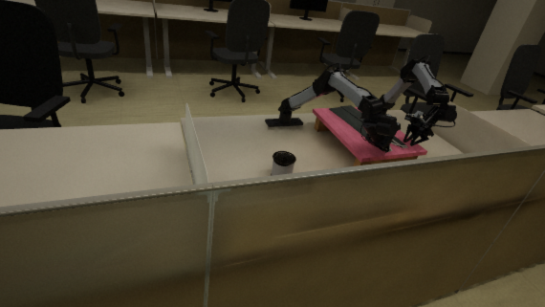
The real-world distance between the light grey desk divider seen at column 195, row 159 and the spot at column 289, row 276 is approximately 52 cm.
Taking depth into account, the spot at column 472, row 282 and the spot at column 42, row 134 are 234 cm apart.
The spot at column 34, row 32 and the spot at column 288, row 229 sit about 173 cm from each other.
The distance separating the spot at column 465, row 134 and the spot at column 275, row 262 is roughly 129 cm.
The scene depth at the spot at column 289, row 276 is 108 cm.
